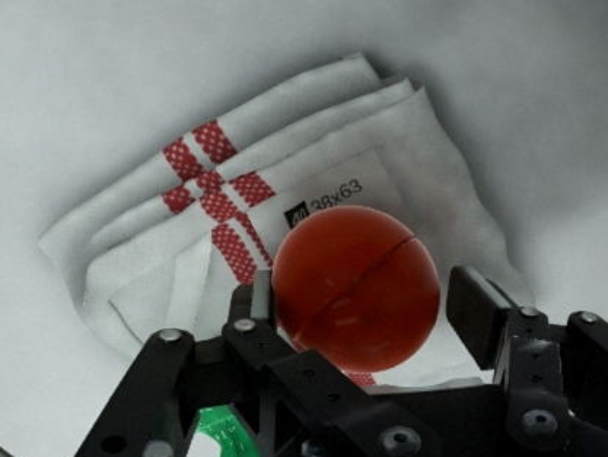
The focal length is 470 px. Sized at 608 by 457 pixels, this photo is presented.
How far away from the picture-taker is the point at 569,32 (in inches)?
5.96

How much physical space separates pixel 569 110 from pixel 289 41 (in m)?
0.118

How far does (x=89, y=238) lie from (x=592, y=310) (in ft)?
0.865

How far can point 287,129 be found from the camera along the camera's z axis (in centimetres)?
14.6

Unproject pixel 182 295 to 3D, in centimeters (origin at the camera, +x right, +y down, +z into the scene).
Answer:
(-4.8, 2.7, 18.1)

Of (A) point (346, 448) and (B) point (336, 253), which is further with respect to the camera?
(B) point (336, 253)

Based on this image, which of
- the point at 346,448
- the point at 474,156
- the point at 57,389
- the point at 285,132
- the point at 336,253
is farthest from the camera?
the point at 57,389

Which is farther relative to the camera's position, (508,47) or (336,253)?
(508,47)

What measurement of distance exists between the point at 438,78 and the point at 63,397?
10.70 inches

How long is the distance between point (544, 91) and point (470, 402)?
13.1 cm

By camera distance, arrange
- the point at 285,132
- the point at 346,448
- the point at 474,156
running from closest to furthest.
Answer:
the point at 346,448, the point at 285,132, the point at 474,156

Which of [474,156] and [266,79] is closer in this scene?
[266,79]

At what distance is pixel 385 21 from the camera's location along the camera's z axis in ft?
0.488

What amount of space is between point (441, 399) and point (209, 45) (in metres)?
0.130

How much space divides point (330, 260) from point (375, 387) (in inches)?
1.55

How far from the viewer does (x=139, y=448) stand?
0.072 meters

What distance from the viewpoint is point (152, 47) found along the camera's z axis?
14.8 cm

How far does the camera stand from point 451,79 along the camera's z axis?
0.161 meters

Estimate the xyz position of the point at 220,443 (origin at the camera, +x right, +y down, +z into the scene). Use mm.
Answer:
(-33, 89, 177)

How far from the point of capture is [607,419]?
9.8 centimetres

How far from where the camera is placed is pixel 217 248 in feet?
0.569

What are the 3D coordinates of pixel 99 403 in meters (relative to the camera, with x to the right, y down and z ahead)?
(-0.123, 0.109, 0.254)

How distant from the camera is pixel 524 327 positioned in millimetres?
115
